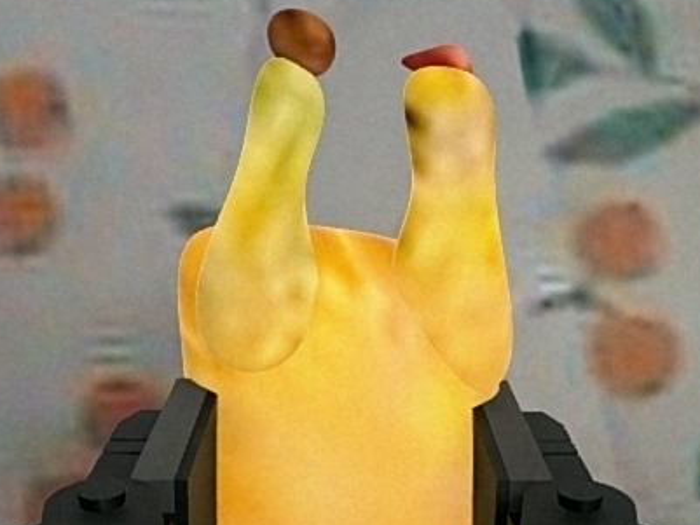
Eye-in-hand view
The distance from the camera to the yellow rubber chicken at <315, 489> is 13.6 centimetres.
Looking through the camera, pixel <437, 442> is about 13.6 centimetres away.
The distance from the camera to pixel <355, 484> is 13.5 centimetres.
